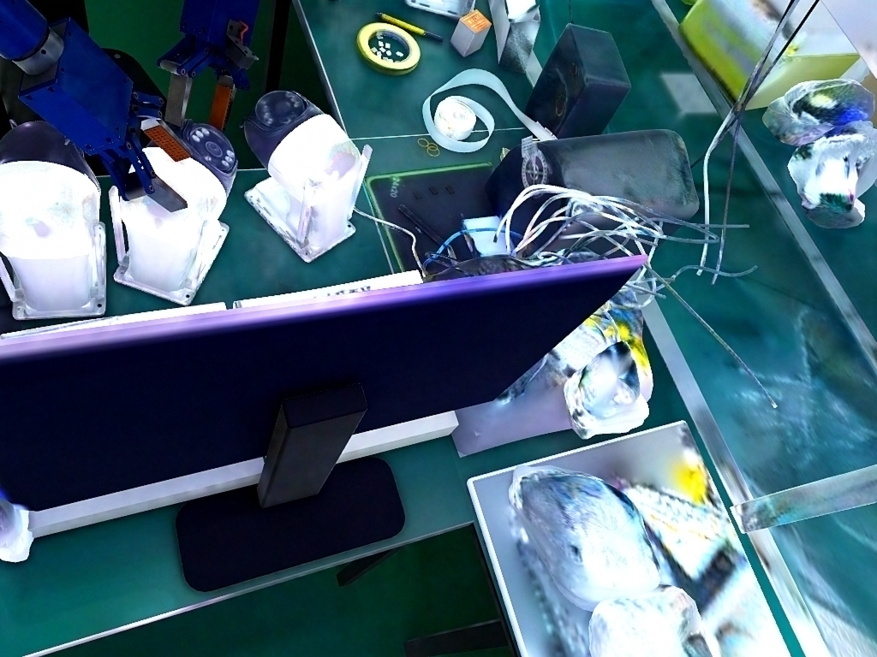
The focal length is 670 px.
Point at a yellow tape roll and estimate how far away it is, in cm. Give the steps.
Pixel: (406, 63)
Endpoints: (356, 38), (418, 59)
Size in the image = √((418 - 356)² + (59 - 38)²) = 65 px
True size ≈ 11.7 cm
Distance = focal length × true size / size in the image = 670 × 11.7 / 65 = 120.6 cm
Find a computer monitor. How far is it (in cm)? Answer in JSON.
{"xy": [225, 365], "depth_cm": 49.2}
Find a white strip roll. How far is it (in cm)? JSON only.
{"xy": [461, 125], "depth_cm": 115.8}
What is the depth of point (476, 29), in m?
1.236
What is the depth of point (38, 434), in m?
0.490
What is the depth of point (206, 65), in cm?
77.1
